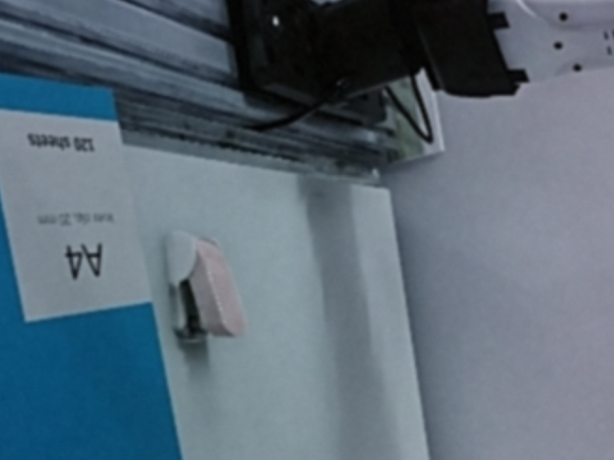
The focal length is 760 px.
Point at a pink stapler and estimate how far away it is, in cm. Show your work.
Pixel: (205, 291)
Edges: (169, 287), (234, 282)
Size in pixels = sqrt((234 - 169)^2 + (287 - 282)^2) = 65 px
Actual size: about 3.5 cm
Distance from the camera = focal length * actual size / size in pixels = 760 * 3.5 / 65 = 40.9 cm
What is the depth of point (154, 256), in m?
0.409
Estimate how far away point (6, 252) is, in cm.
28.5
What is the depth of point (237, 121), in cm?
51.4
